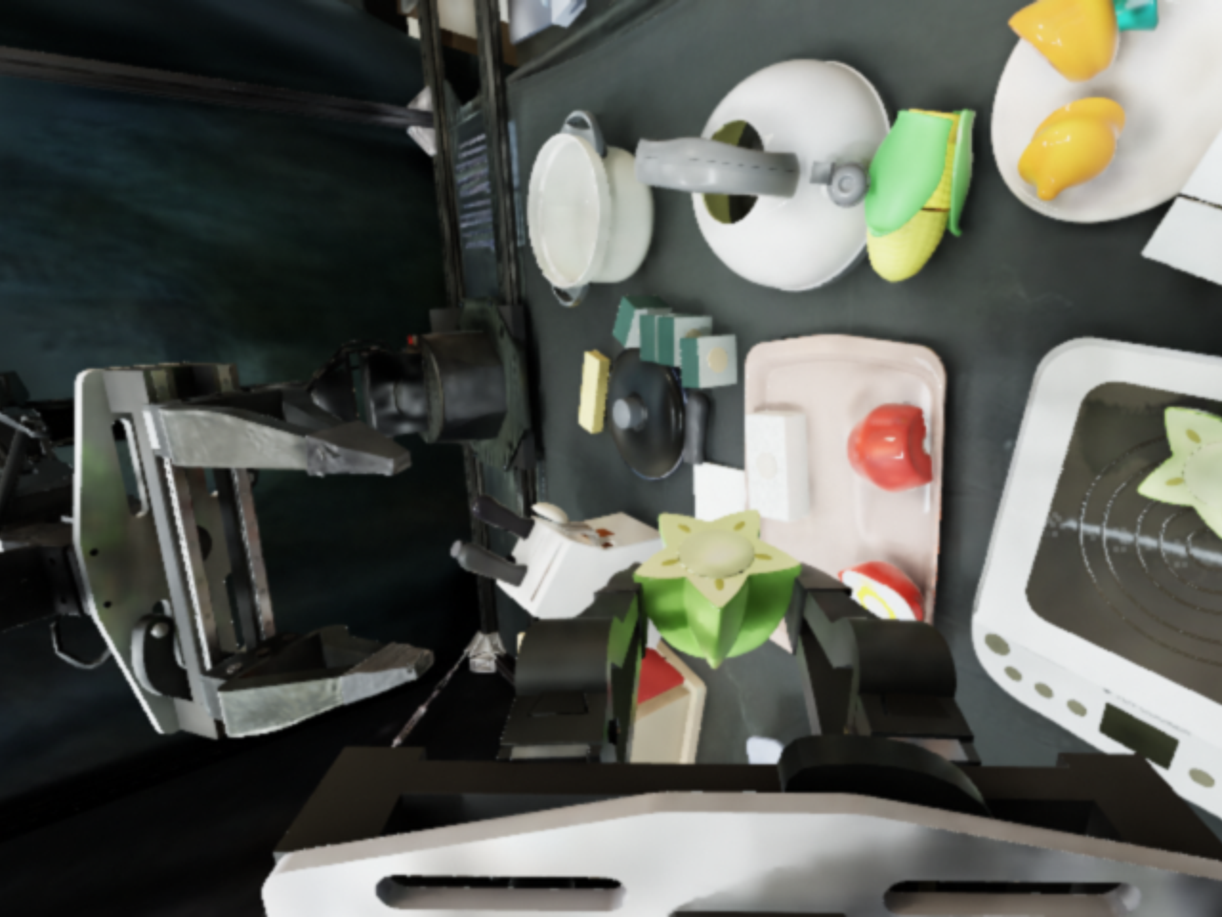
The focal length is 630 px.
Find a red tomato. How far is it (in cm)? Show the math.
Pixel: (905, 463)
Edges: (883, 403), (892, 492)
Size in pixels = √((892 − 883)² + (492 − 403)²) = 89 px
Actual size ≈ 5.1 cm
Depth = focal length × actual size / size in pixels = 630 × 5.1 / 89 = 36.1 cm
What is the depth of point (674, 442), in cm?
52.6
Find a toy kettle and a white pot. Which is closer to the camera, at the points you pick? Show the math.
Toy kettle: at (764, 205), depth ≈ 33.5 cm
White pot: at (569, 234), depth ≈ 57.7 cm
Comparison: 33.5 < 57.7
Closer to the camera: toy kettle
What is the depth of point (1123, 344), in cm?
24.9
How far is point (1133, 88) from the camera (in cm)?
25.7
